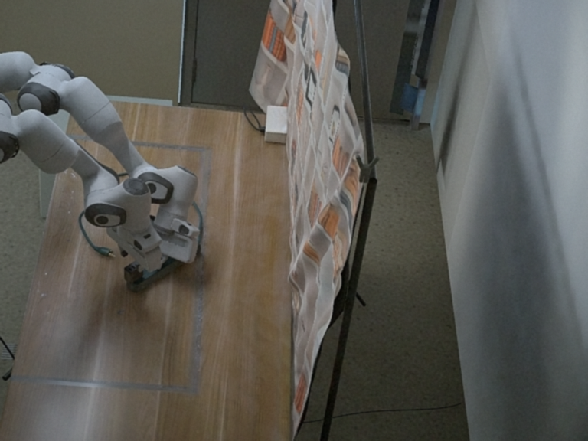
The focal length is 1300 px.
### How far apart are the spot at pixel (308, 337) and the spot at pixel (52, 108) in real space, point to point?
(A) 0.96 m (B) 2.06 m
A

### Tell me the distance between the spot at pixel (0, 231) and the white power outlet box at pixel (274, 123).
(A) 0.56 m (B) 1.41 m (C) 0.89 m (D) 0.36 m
B

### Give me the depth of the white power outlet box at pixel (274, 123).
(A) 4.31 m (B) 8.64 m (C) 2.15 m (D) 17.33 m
A

